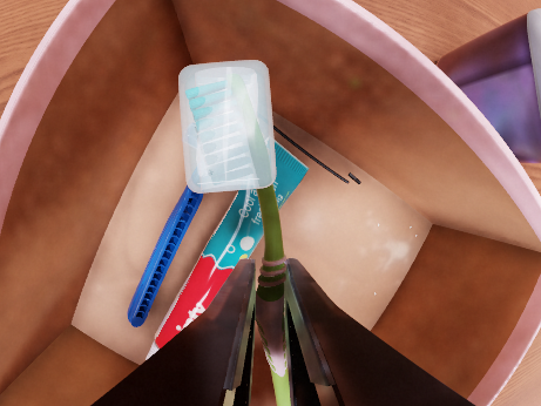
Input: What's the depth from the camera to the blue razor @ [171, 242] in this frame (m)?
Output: It's roughly 0.135 meters from the lens.
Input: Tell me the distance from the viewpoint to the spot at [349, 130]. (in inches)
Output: 4.5 inches from the camera.
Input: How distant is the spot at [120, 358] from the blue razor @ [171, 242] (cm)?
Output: Somewhere around 9.2 centimeters.
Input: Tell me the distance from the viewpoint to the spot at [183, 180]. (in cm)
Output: The depth is 14.2 centimeters.
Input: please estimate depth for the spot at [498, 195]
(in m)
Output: Roughly 0.078 meters from the viewpoint.
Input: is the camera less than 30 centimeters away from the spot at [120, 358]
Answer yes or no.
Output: yes
